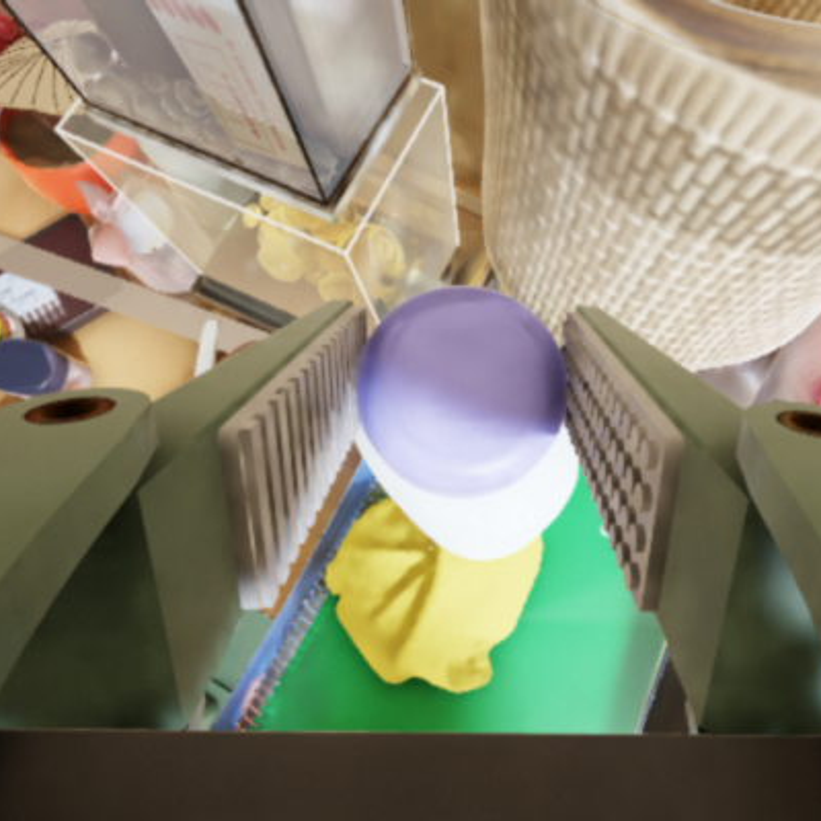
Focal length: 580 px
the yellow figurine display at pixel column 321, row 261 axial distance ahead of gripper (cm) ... 22.9
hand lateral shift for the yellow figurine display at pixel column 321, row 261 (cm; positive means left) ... 8.7
